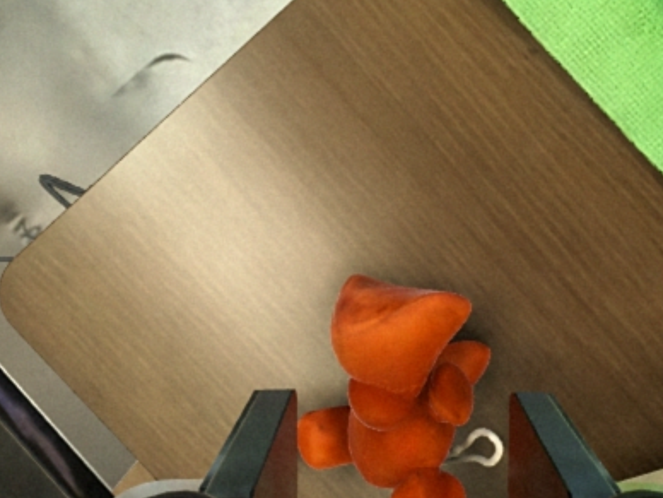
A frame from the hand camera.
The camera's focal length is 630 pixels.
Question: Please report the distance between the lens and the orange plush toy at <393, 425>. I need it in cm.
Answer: About 19.4 centimeters.

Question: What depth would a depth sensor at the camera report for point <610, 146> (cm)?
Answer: Somewhere near 20.7 centimeters.

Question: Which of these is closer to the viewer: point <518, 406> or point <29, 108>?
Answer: Closer: point <518, 406>

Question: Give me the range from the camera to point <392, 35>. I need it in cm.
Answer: Its depth is about 20.8 centimeters.

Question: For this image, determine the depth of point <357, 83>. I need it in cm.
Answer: Roughly 21.2 centimeters.

